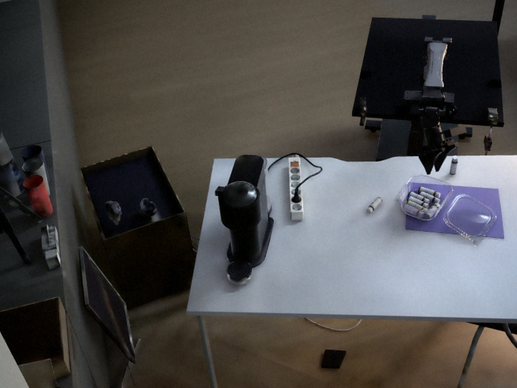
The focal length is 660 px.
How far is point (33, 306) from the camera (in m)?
2.05
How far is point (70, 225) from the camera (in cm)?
281.0
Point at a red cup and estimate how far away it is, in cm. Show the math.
Position in the image: (36, 189)
Opposite edges: (31, 175), (44, 218)
Apparent size = √((44 − 31)² + (218 − 175)²) = 45 px
Real size ≈ 16.8 cm
Distance = focal length × real size / apparent size = 660 × 16.8 / 45 = 246.4 cm
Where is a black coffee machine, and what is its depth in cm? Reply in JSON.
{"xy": [235, 208], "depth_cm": 205.8}
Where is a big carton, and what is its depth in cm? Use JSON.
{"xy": [159, 242], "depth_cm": 294.9}
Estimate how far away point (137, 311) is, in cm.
312.5
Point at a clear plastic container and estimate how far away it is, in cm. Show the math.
Position in the image: (473, 227)
Opposite edges: (450, 202), (488, 230)
Apparent size = √((488 − 450)² + (230 − 202)²) = 47 px
Real size ≈ 15.8 cm
Distance = focal length × real size / apparent size = 660 × 15.8 / 47 = 221.9 cm
